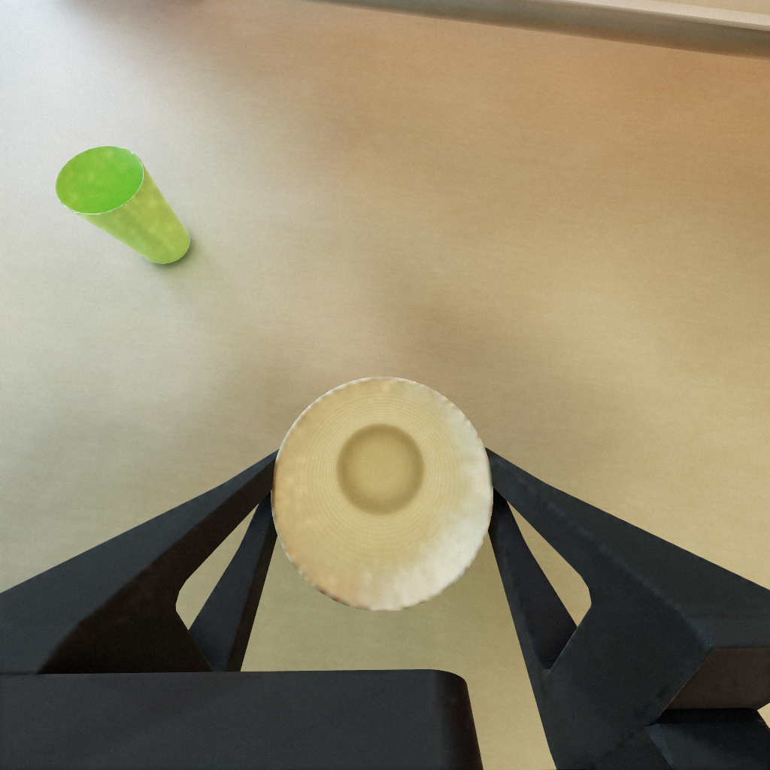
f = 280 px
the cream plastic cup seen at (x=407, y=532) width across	0.078 metres.
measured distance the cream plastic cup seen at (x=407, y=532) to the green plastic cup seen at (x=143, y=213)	0.356 metres.
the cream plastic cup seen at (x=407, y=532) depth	0.136 metres.
